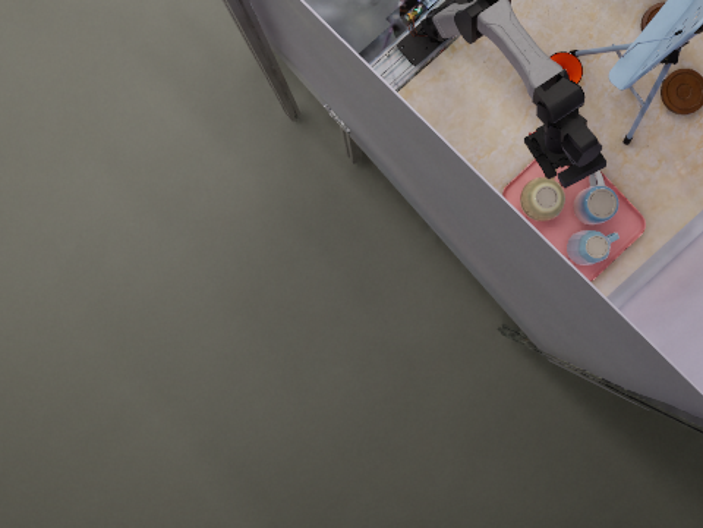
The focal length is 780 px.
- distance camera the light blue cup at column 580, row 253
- 176 cm
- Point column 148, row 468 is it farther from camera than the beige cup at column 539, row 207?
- yes
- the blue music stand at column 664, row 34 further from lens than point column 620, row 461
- no
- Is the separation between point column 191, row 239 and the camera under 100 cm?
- no
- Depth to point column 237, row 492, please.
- 264 cm
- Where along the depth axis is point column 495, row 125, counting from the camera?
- 187 cm
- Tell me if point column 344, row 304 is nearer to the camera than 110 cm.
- no
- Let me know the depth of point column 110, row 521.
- 265 cm
